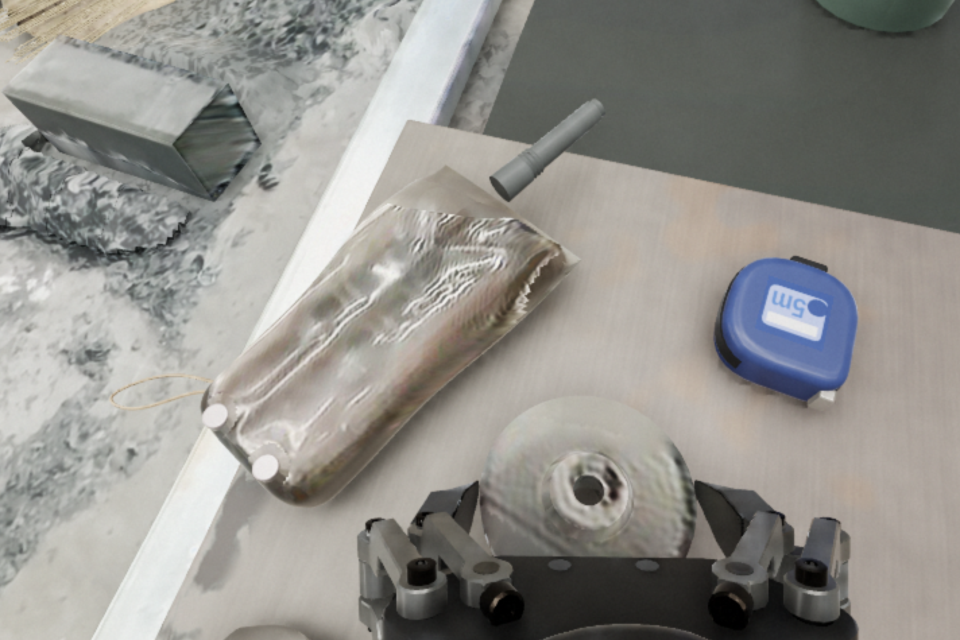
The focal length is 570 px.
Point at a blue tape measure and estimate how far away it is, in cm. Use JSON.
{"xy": [804, 353], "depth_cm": 25.3}
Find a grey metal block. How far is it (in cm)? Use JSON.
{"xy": [101, 124], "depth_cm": 53.8}
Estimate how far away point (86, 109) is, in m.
0.540
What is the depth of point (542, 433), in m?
0.231
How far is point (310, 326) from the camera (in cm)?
23.3
